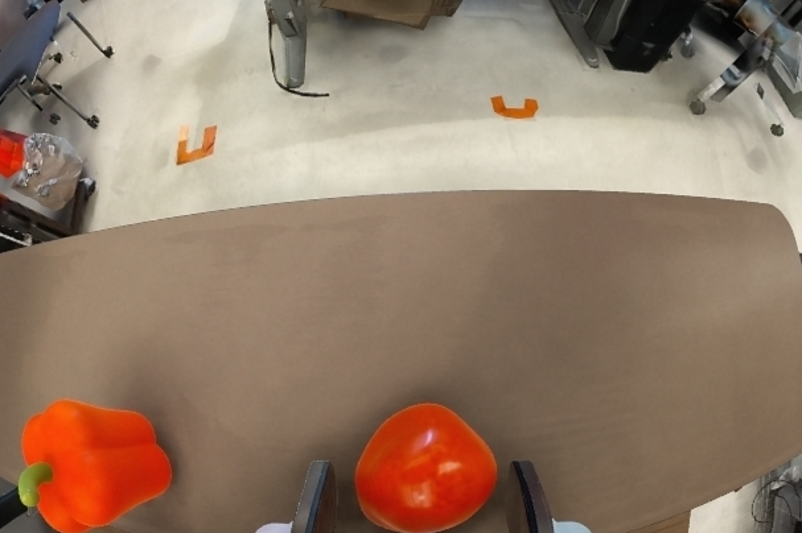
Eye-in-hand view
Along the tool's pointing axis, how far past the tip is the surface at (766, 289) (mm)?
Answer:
42
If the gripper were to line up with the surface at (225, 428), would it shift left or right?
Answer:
left
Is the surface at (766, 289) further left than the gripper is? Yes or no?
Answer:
No.
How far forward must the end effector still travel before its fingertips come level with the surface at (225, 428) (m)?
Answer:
0.009
